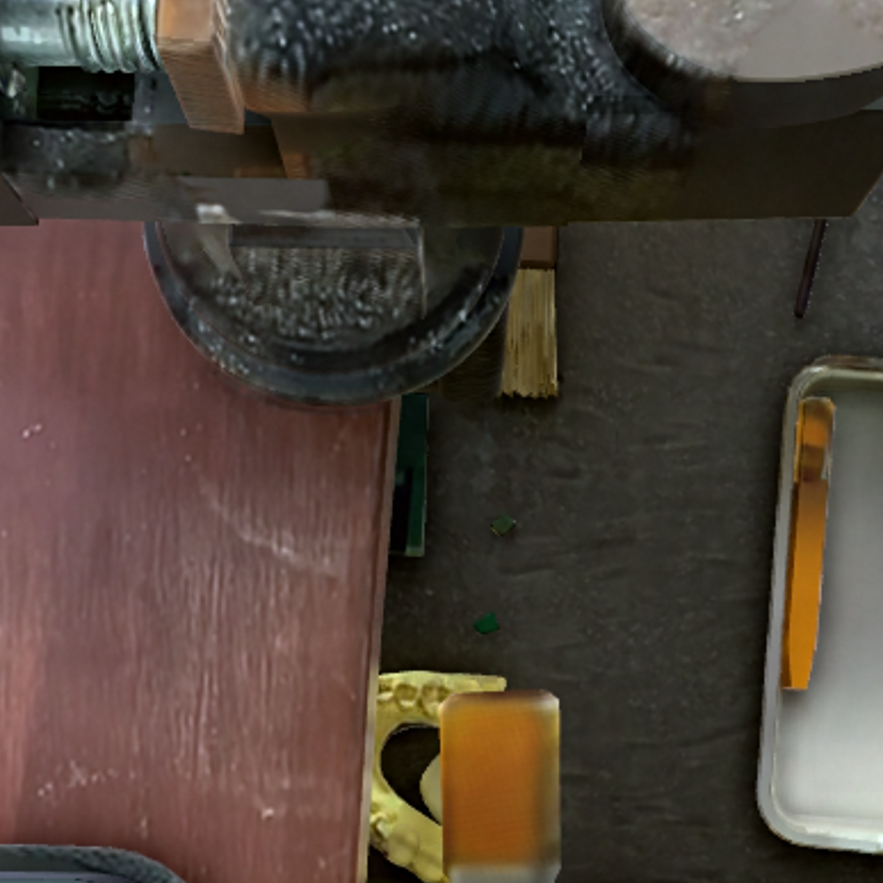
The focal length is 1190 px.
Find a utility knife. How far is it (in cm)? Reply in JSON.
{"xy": [797, 626], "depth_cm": 36.2}
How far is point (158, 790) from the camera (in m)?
0.20
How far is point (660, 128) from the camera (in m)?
0.15
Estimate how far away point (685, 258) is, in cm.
38.7
